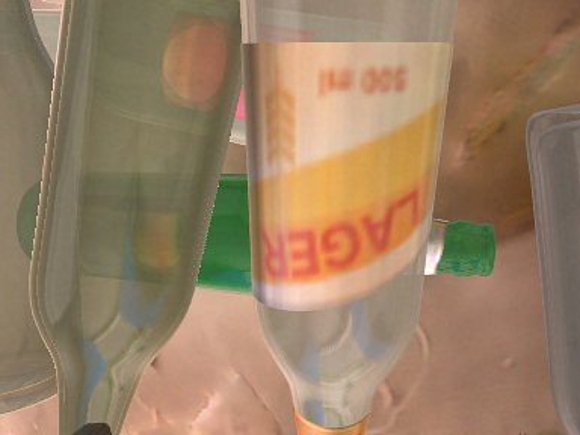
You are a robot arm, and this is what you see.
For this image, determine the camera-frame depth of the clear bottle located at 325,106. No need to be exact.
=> approximately 5 inches
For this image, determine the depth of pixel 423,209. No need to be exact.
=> approximately 6 inches
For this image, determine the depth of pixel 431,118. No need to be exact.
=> approximately 5 inches
